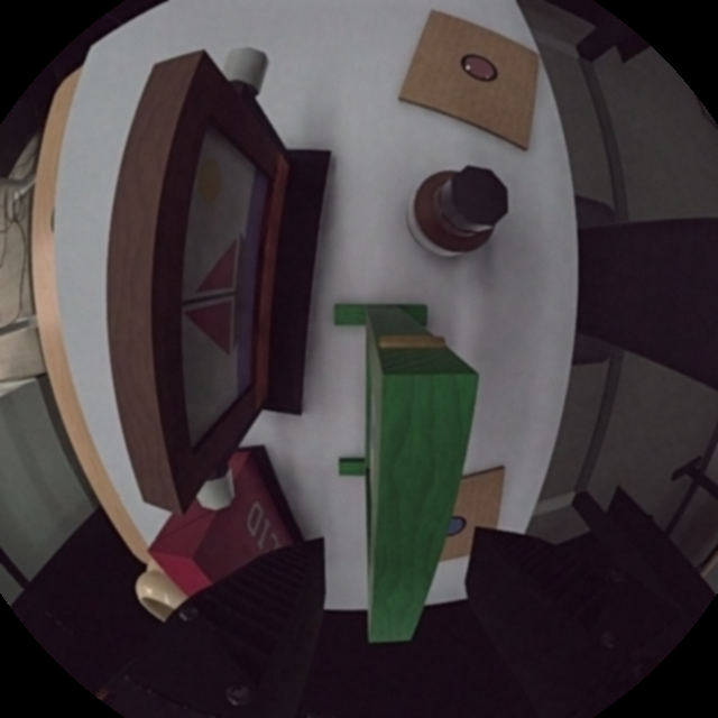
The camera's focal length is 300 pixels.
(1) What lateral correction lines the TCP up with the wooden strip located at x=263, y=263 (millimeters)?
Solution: 66 left
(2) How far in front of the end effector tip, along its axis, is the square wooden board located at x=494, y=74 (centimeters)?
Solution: 4.2
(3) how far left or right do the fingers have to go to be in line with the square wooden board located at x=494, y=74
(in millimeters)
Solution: 95 right
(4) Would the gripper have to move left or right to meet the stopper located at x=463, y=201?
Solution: right
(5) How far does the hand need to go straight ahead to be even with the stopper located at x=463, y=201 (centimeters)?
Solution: 3.0
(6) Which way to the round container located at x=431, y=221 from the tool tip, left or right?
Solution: right
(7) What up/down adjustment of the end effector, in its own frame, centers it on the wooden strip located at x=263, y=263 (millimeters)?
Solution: 124 up
